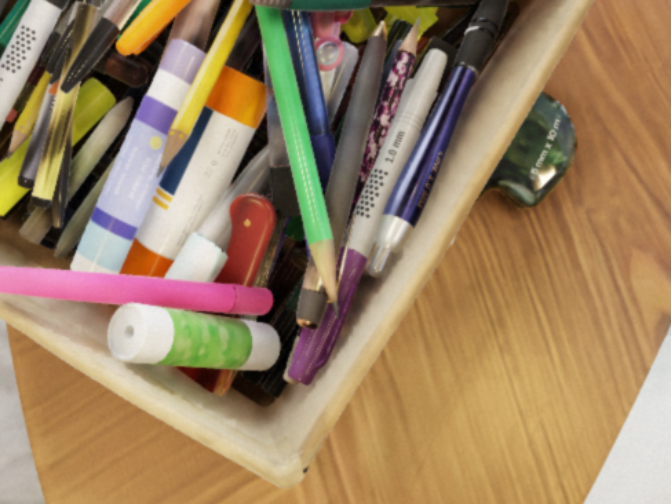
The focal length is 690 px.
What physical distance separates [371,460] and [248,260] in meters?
0.114

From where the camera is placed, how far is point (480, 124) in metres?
0.244

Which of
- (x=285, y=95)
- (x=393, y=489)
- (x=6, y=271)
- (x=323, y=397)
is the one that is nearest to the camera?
(x=6, y=271)

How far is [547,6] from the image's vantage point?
0.253 meters

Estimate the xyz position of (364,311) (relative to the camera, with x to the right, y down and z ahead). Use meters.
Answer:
(0.010, 0.021, 0.247)

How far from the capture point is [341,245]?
248mm

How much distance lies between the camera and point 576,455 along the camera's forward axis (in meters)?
0.329

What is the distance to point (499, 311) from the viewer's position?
1.074 feet

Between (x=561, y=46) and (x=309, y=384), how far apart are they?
0.468 ft

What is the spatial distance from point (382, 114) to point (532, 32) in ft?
0.199

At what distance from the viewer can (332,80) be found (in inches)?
10.85

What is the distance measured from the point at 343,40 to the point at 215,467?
0.656ft

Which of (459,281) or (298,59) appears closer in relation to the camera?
(298,59)

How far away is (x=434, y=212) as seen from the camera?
0.780ft

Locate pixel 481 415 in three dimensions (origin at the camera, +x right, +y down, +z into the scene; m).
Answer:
(0.065, 0.073, 0.324)

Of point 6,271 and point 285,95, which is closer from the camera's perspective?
point 6,271

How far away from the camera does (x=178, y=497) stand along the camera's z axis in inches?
11.93
